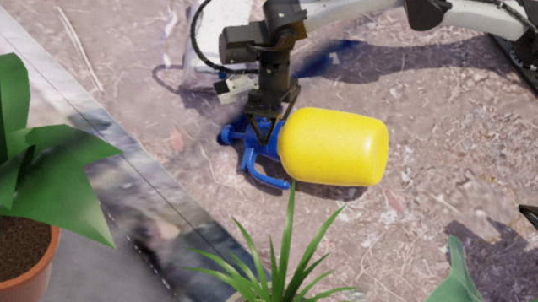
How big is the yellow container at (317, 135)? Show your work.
True size ≈ 20.2 cm
Opposite edges: (277, 140), (387, 155)
Size in the image = √((387 - 277)² + (155 - 140)²) = 111 px
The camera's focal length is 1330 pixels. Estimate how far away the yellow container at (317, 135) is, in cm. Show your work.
Distance from the camera = focal length · true size / size in the image = 1330 · 20.2 / 111 = 242.0 cm
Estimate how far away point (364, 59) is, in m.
2.632
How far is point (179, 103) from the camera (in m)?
2.576
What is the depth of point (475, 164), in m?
2.494
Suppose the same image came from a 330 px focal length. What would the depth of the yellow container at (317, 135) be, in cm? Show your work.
Distance from the camera = focal length · true size / size in the image = 330 · 20.2 / 111 = 60.1 cm
